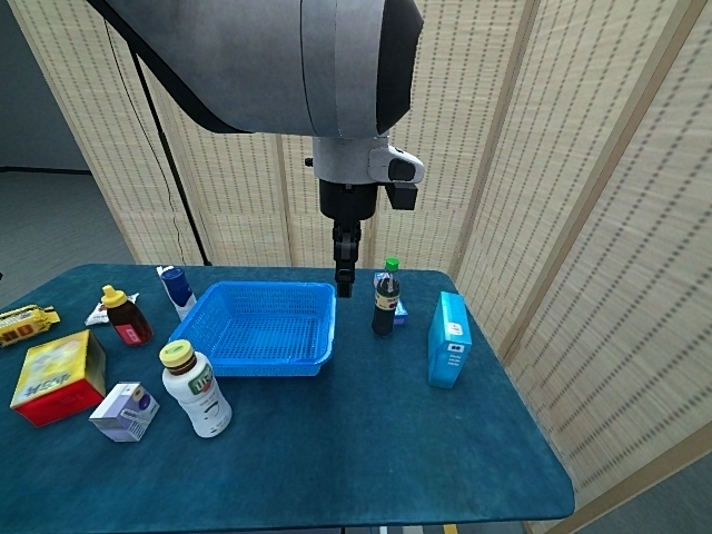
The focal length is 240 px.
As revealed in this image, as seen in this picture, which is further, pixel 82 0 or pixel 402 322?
pixel 82 0

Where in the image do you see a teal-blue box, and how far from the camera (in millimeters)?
[454, 329], 511 millimeters

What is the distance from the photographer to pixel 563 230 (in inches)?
29.03

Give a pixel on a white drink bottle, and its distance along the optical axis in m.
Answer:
(187,385), 0.375 m

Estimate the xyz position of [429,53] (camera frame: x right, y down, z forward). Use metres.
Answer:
(0.276, -0.796, 0.910)

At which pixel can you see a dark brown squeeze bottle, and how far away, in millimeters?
(139, 328), 605 millimeters

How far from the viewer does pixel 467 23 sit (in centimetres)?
85.1

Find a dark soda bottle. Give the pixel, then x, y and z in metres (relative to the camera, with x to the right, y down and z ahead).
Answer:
(385, 282), at (0.072, 0.037, 0.593)

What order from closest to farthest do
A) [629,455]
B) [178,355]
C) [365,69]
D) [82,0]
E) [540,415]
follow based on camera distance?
[365,69], [178,355], [629,455], [540,415], [82,0]

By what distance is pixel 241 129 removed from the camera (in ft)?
0.635

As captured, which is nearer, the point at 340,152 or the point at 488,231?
the point at 340,152

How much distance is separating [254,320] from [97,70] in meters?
1.282

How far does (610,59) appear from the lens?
1.983 ft

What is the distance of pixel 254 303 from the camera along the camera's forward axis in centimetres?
71.2

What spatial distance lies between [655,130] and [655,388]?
1.819 ft

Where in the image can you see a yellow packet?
[25, 318]

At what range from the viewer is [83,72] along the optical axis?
1017 millimetres

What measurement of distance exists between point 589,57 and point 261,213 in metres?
1.368

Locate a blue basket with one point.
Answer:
(221, 340)

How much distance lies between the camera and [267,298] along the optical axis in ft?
2.326

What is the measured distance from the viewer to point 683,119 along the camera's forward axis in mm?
483

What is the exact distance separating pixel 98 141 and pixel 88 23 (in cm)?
44.9

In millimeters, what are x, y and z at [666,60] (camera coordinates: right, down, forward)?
(643, -427, 504)
